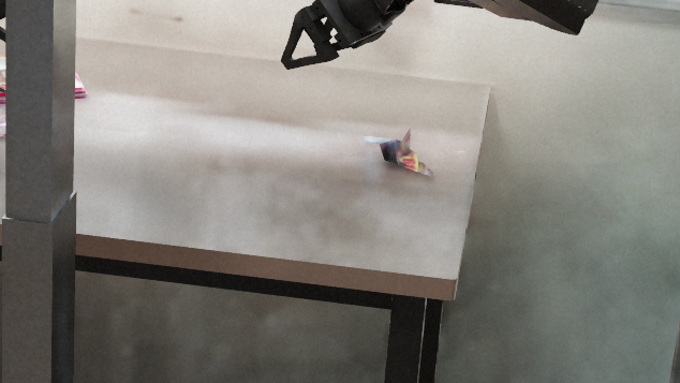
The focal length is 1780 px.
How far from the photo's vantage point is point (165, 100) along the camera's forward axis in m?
2.263

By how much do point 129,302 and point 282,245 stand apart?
0.767 meters

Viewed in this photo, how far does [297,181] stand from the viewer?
2.059 metres

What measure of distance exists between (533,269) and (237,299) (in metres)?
0.432

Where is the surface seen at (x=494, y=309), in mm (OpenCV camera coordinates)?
(222, 169, 2545)

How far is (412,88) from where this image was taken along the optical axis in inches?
93.27

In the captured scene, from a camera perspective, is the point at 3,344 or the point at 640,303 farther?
the point at 640,303

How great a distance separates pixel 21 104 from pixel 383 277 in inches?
19.23

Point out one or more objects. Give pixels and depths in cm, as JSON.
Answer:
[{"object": "paper crane", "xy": [402, 157], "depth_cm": 212.0}]

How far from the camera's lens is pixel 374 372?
2612 mm

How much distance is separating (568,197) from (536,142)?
0.309 ft

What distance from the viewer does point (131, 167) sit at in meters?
2.061

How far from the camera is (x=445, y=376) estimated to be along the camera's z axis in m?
2.598

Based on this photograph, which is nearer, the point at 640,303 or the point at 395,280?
the point at 395,280

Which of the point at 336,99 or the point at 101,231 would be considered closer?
the point at 101,231

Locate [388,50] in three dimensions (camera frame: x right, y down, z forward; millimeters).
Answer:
(66, -191, 2414)

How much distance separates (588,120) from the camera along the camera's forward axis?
2414 millimetres

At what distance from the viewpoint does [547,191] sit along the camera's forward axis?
246.3 cm
